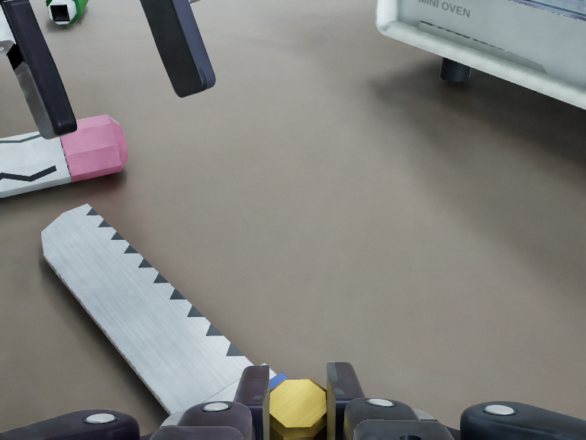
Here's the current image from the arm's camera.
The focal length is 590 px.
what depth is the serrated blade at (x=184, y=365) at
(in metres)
0.191 m.
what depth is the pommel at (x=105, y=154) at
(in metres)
0.294 m.
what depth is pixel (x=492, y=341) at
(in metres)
0.216 m.
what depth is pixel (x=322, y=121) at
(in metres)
0.362 m.
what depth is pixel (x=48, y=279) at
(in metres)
0.244 m.
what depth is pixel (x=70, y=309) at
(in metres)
0.230 m.
